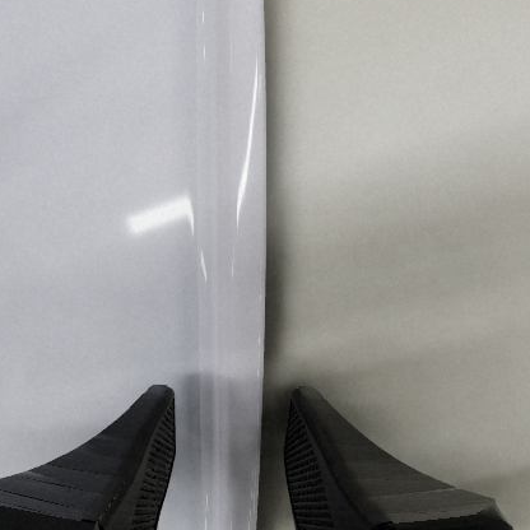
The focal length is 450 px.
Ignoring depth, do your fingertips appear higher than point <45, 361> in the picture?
no

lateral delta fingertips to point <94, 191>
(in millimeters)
41 mm left

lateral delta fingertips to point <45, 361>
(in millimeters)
65 mm left

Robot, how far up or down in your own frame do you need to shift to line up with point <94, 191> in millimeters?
57 mm up

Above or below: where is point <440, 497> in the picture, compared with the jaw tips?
below

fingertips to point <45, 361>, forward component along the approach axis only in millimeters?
about 29 mm

